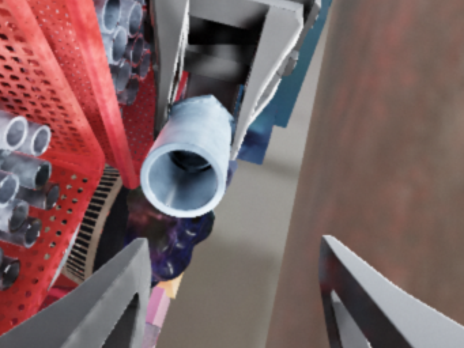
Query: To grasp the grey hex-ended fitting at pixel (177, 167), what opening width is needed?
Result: About 3.1 cm.
